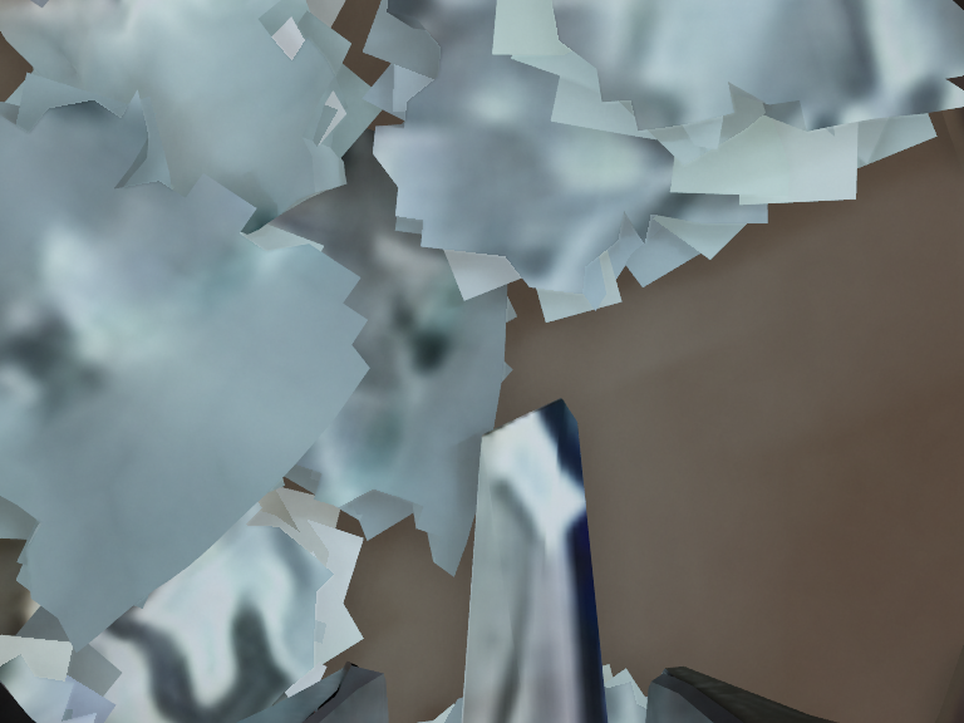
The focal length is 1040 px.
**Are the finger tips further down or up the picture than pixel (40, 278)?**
down

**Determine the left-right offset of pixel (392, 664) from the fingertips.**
left by 1.9 centimeters

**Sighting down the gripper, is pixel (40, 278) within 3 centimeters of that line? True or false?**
false

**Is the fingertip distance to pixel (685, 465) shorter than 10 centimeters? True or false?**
true

